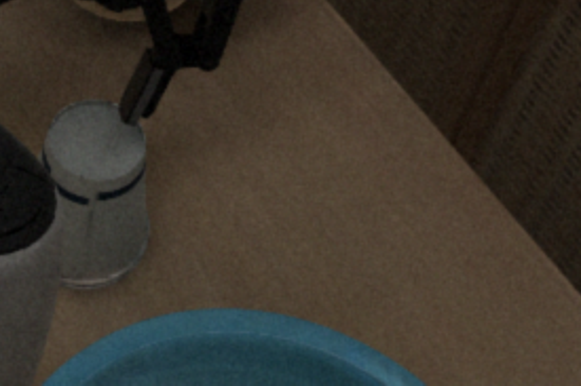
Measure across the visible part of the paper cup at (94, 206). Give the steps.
Real size ≈ 11.0 cm
Endpoints: (89, 99), (98, 284)
Size in the image = √((98 - 89)² + (284 - 99)²) = 185 px
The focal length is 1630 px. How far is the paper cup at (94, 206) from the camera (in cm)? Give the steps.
Distance = focal length × real size / size in the image = 1630 × 11.0 / 185 = 96.9 cm
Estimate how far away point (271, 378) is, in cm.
82.5
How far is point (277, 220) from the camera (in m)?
0.972
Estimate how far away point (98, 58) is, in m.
1.039
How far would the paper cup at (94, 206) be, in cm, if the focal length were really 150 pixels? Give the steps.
Distance = focal length × real size / size in the image = 150 × 11.0 / 185 = 8.9 cm
